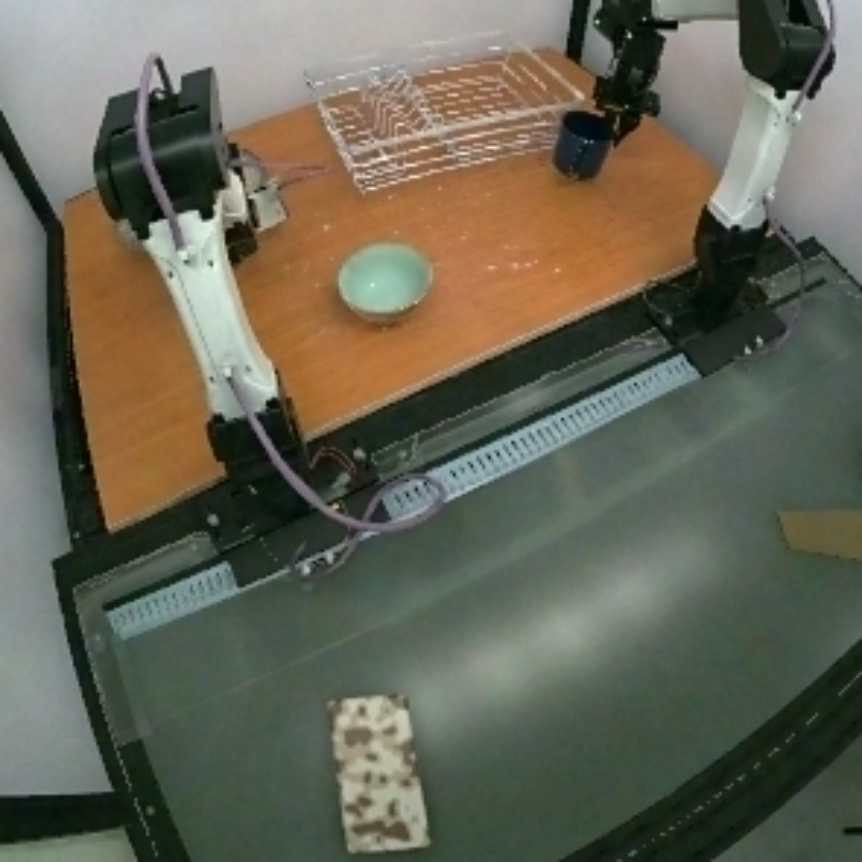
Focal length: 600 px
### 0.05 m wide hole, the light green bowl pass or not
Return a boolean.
False

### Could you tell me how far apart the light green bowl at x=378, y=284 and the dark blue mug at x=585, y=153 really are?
Approximately 0.380 m.

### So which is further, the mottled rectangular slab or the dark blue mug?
The dark blue mug.

